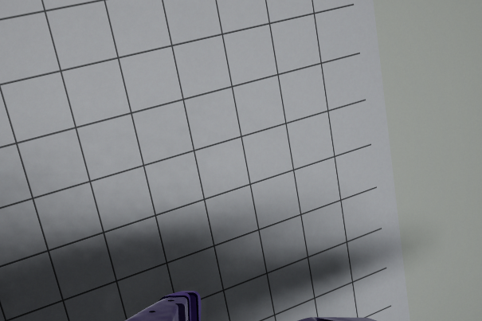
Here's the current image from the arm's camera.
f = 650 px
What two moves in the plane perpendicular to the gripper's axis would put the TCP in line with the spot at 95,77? 1.8 inches left, 2.5 inches up
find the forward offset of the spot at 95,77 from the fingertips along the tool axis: 0.8 inches
